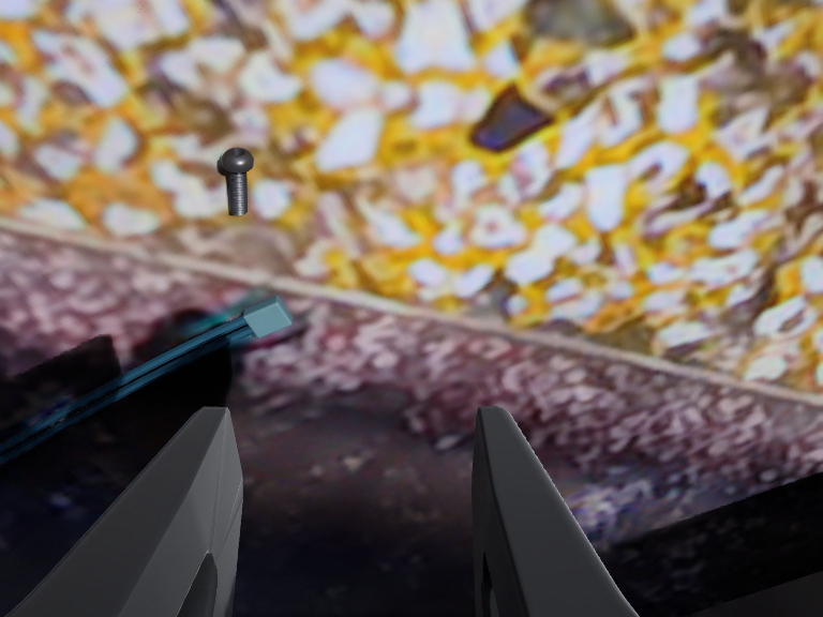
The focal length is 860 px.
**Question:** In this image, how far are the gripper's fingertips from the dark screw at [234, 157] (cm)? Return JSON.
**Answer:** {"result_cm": 10.7}

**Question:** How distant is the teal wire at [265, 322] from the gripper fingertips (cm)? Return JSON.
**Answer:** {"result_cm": 12.4}

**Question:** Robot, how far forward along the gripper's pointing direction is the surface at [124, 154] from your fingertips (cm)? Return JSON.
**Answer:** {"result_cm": 10.3}

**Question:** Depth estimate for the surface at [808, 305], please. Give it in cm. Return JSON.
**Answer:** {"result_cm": 23.7}

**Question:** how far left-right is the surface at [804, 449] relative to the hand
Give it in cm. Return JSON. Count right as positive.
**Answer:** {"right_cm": 13.1}

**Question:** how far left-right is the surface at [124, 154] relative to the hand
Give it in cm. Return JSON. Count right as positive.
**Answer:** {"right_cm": -5.7}

